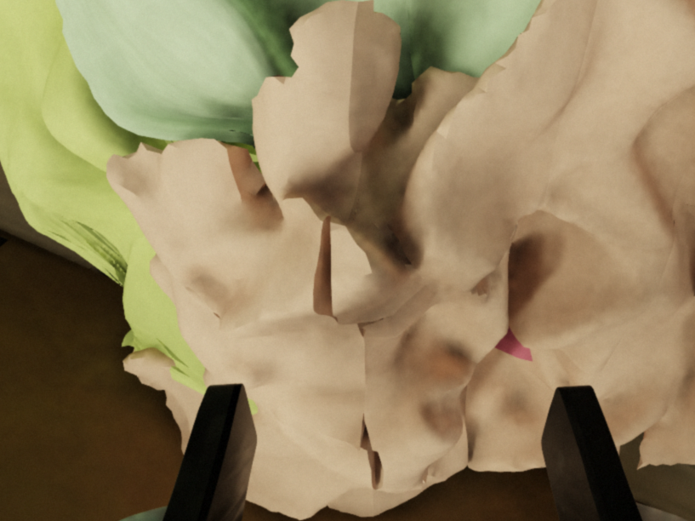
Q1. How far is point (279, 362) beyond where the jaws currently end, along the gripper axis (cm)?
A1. 2.1

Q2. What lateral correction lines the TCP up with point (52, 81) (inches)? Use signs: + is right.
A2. -4.1

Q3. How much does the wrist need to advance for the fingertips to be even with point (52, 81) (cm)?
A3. 8.9

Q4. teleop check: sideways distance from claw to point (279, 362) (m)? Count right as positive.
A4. -0.032

